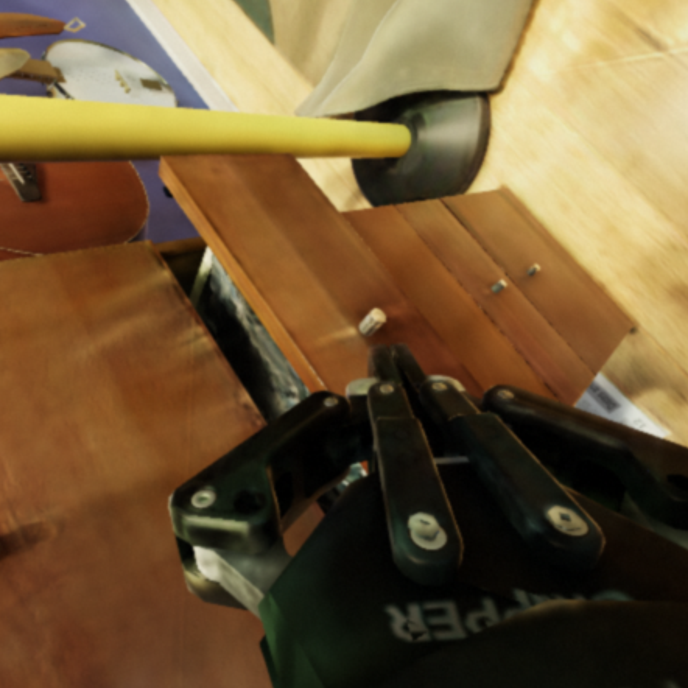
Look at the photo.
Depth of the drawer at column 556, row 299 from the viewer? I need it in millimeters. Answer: About 658 millimeters.
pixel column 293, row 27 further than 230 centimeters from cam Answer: no
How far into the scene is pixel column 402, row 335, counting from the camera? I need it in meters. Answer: Estimated at 0.290 meters.
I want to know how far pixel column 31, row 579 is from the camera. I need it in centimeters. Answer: Estimated at 18.2 centimeters.
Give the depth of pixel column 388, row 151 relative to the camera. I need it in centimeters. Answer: Depth: 84.0 centimeters.
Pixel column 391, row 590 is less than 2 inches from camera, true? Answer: no
